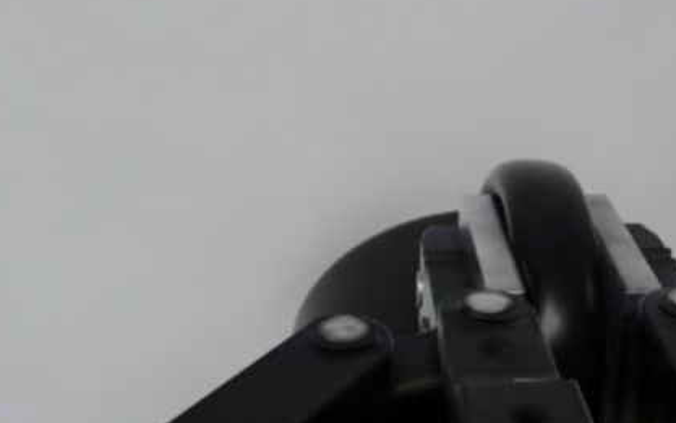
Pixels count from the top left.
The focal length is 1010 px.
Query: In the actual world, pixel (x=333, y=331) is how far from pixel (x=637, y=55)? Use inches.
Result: 6.0 in.
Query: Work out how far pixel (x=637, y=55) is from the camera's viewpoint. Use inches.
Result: 9.5 in.
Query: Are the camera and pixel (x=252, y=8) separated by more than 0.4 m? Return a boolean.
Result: False
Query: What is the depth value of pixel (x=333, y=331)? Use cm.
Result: 11.6 cm.
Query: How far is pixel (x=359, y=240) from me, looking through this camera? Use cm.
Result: 25.0 cm.
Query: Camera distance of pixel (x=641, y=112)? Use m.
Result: 0.248 m.
